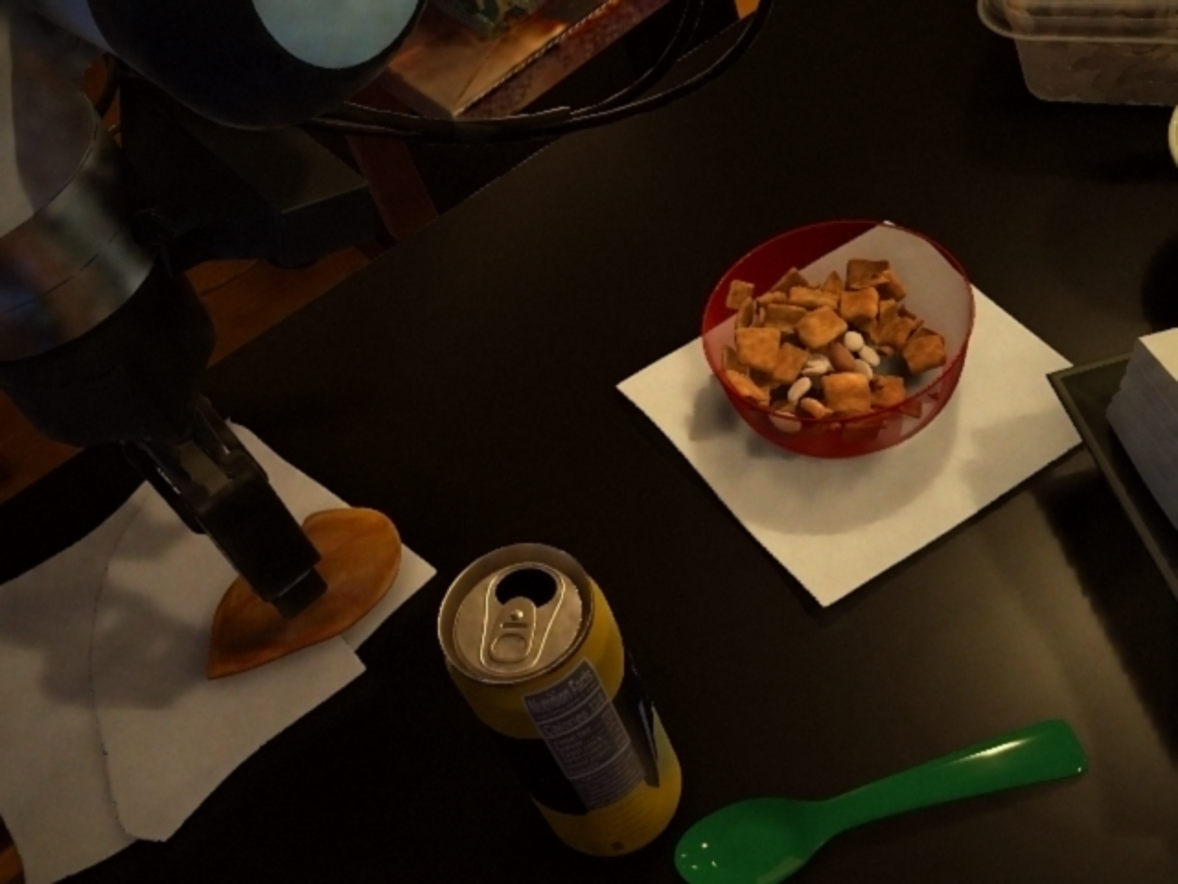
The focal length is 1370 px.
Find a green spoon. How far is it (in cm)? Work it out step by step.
Position in the image: (761, 838)
Endpoints: (675, 864), (1085, 756)
Size in the image = √((1085 - 675)² + (864 - 756)²) = 424 px
Actual size ≈ 15.6 cm
Distance from the camera = focal length × actual size / size in the image = 1370 × 15.6 / 424 = 50.4 cm
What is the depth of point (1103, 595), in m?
0.545
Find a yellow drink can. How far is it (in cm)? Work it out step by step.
Position in the image: (606, 730)
Endpoints: (497, 745), (631, 656)
Size in the image = √((631 - 497)² + (745 - 656)²) = 161 px
Actual size ≈ 5.4 cm
Distance from the camera = focal length × actual size / size in the image = 1370 × 5.4 / 161 = 46.0 cm
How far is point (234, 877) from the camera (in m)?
0.562
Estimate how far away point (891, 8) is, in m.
0.804
